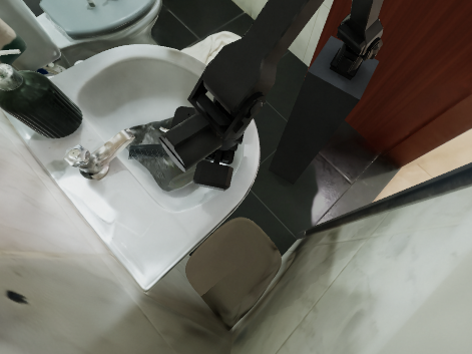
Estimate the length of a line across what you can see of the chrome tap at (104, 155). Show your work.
Physical size: about 11.0 cm
Edges: (85, 177), (129, 129)
Size in pixels = sqrt((129 - 85)^2 + (177 - 129)^2) = 65 px
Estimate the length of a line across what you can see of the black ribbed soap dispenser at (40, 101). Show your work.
Physical size: about 8.4 cm
Edges: (25, 125), (53, 83)
Size in pixels = sqrt((53 - 25)^2 + (125 - 83)^2) = 50 px
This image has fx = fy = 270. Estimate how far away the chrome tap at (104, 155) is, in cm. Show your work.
Depth = focal length * physical size / size in pixels = 270 * 11.0 / 65 = 45.7 cm
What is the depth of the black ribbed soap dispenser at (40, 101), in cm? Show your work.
Depth = focal length * physical size / size in pixels = 270 * 8.4 / 50 = 45.4 cm
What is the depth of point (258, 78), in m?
0.304
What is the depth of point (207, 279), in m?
0.853
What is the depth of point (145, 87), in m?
0.642
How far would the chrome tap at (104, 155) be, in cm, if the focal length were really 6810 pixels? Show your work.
Depth = focal length * physical size / size in pixels = 6810 * 11.0 / 65 = 1152.5 cm
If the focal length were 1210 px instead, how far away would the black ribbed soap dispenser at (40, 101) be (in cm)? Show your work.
Depth = focal length * physical size / size in pixels = 1210 * 8.4 / 50 = 203.3 cm
